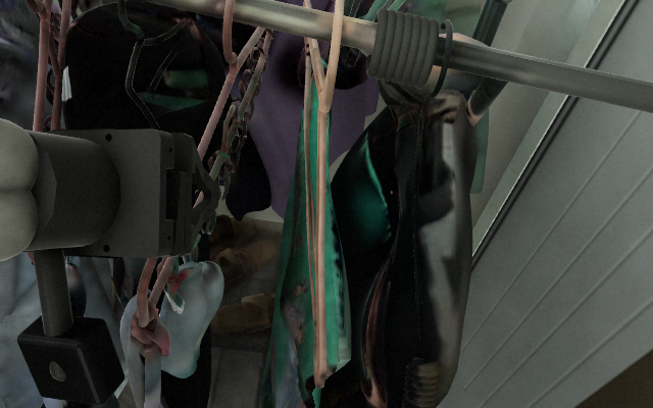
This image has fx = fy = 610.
1. Which of the spot at x=31, y=294 or the spot at x=298, y=79 is the shorter distance from the camera?
The spot at x=31, y=294.
2. Which of the spot at x=178, y=396 or the spot at x=105, y=80 is the shorter distance from the camera?
The spot at x=105, y=80.
3. Which of the spot at x=105, y=37 or the spot at x=157, y=251 is the shorter distance from the camera?
The spot at x=157, y=251.
4. I want to know how far the peach hanger at x=312, y=46 is from the spot at x=178, y=396.
45.9 centimetres.
5. How much distance separates the camera from the spot at x=167, y=100?
53.6 centimetres.
